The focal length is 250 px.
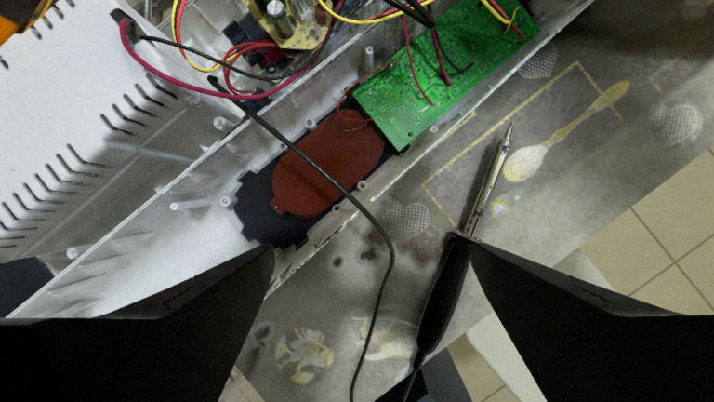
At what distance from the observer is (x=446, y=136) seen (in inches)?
8.64

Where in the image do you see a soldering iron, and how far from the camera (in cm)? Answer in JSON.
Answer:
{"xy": [442, 307], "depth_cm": 20.8}

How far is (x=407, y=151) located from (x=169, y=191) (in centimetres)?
17.5

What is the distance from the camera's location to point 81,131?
12.4 centimetres

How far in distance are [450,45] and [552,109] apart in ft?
0.35

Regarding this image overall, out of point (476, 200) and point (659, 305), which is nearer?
point (476, 200)

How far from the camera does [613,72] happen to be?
209 millimetres

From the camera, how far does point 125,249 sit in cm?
19.1

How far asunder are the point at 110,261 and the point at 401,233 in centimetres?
23.6

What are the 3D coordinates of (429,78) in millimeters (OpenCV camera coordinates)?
(57, -96, 193)

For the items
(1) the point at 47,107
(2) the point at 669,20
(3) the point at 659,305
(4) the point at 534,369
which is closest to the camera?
(4) the point at 534,369

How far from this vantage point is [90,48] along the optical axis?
123mm

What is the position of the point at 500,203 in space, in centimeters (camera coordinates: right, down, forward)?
(12.9, 0.2, 22.2)

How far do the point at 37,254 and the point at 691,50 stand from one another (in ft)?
1.67

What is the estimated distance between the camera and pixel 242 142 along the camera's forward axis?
0.18 meters

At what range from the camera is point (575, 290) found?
64 millimetres

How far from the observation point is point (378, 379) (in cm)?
23.9
